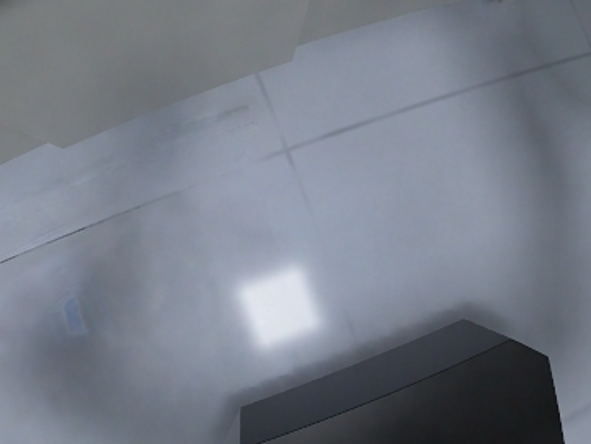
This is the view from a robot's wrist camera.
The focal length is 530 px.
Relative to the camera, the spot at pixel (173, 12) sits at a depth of 557 mm.
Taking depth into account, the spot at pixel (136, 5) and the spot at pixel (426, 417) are 727 mm apart.
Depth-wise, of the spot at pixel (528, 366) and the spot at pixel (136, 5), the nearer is the spot at pixel (136, 5).
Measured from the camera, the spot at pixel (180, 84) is 831 mm away.
